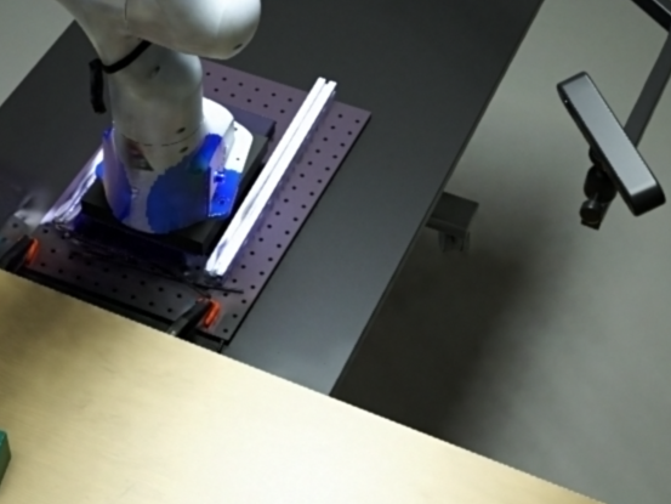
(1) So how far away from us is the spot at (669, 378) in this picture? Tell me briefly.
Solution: About 284 centimeters.
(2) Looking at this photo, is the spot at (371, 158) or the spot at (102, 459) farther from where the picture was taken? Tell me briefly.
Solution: The spot at (371, 158) is the more distant one.
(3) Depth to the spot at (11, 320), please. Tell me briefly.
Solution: Roughly 171 centimeters from the viewpoint.
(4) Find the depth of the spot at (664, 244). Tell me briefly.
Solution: I'd estimate 307 centimeters.
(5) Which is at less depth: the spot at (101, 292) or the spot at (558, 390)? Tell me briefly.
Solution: The spot at (101, 292), it seems.
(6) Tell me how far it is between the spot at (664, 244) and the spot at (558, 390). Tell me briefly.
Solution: Approximately 45 centimeters.
